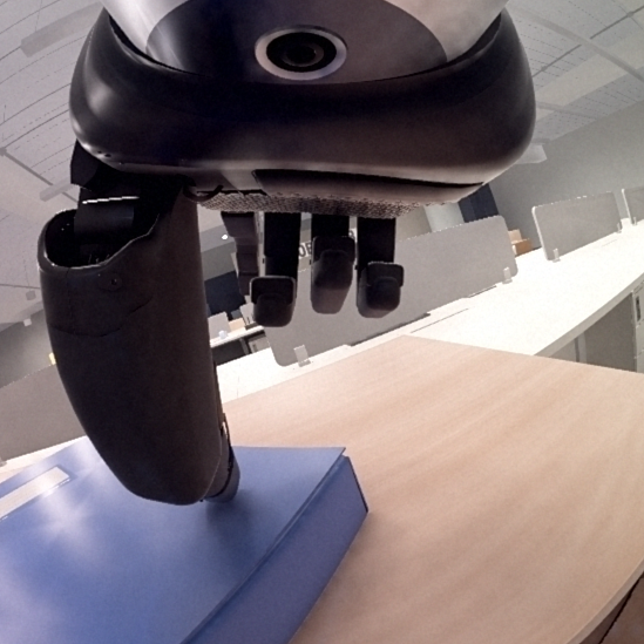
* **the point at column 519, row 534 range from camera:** 8.9 centimeters
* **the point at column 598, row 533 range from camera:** 6.8 centimeters
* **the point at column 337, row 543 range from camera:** 10.9 centimeters
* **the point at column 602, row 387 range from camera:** 14.7 centimeters
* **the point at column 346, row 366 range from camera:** 41.0 centimeters
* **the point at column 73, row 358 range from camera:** 4.5 centimeters
